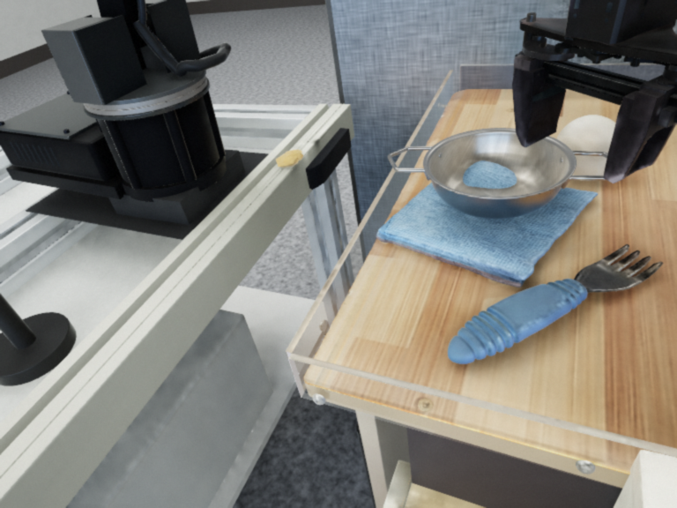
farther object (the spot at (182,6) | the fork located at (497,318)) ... The spot at (182,6)
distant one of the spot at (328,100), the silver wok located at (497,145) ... The spot at (328,100)
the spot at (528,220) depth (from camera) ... 31 centimetres
